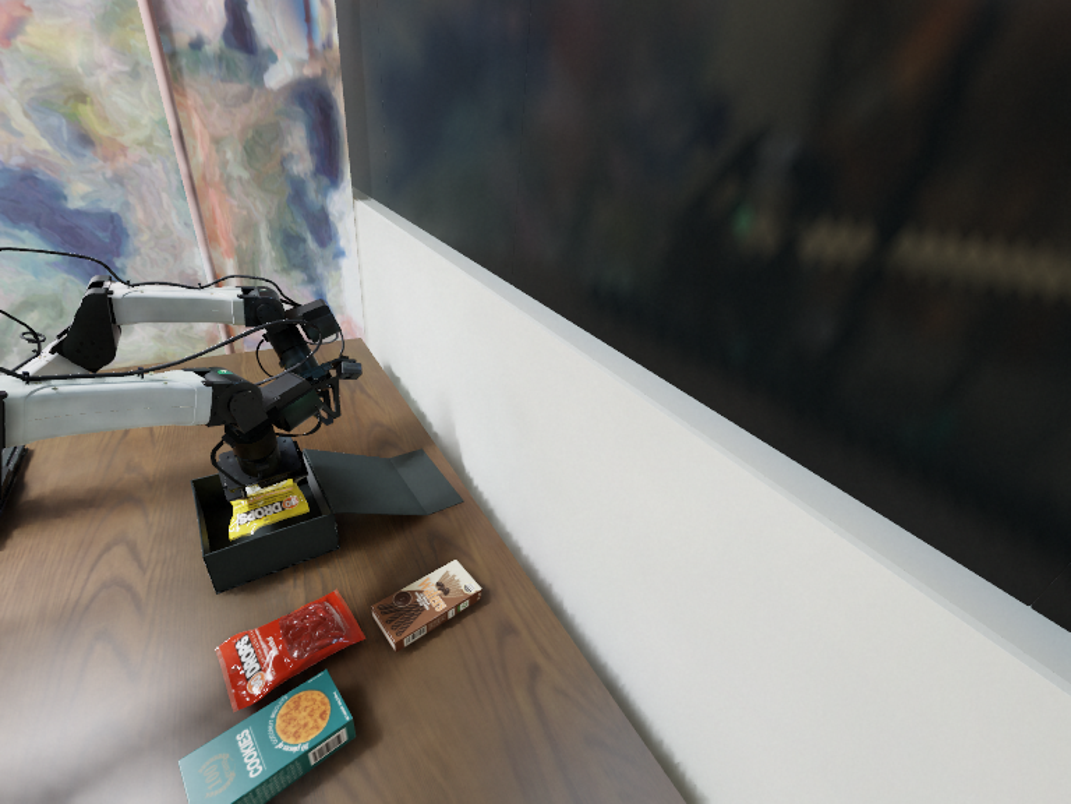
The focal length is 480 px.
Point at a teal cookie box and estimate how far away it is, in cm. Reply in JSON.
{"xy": [292, 736], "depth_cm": 54.1}
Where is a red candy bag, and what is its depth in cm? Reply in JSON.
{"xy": [241, 656], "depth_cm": 63.9}
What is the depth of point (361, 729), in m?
0.592
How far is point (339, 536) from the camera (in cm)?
85.1
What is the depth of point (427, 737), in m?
0.591
